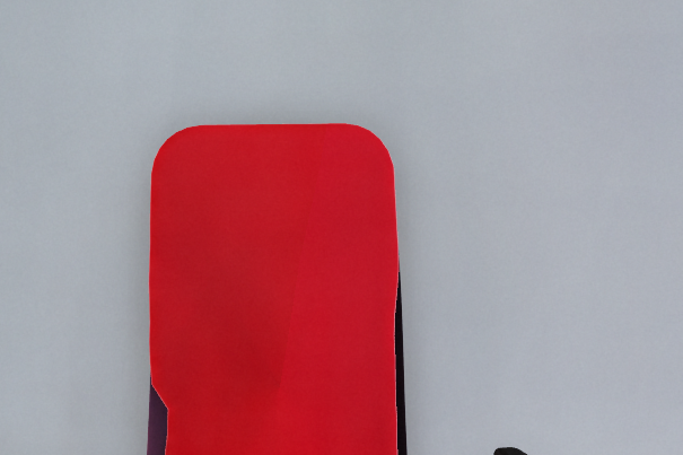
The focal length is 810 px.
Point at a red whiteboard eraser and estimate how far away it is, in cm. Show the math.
Position in the image: (255, 423)
Edge pixels: (149, 338), (402, 338)
Span in pixels = 402 - 149 = 253 px
Real span ≈ 4.8 cm
Depth = focal length · real span / span in pixels = 810 · 4.8 / 253 = 15.4 cm
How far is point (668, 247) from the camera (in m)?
0.180
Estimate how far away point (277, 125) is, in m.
0.162
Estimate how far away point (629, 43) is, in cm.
19.2
